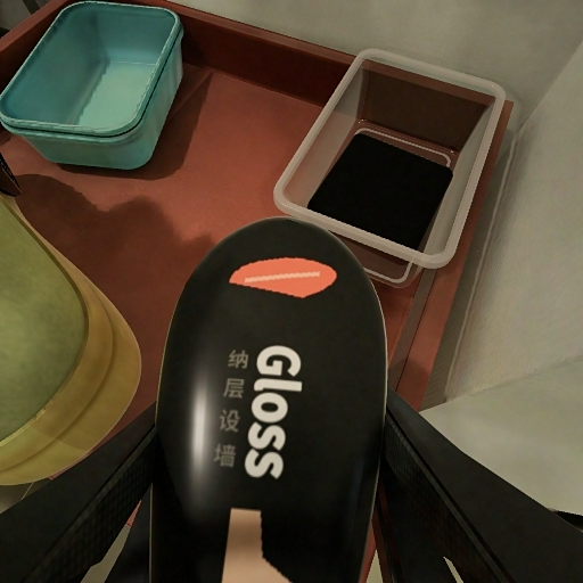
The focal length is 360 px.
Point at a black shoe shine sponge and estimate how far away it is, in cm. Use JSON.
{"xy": [292, 313], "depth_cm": 7.9}
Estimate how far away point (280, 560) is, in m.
0.060
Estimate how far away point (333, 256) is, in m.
0.086
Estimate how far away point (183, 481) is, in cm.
6.6
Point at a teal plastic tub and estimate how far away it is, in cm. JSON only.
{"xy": [80, 73], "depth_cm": 37.1}
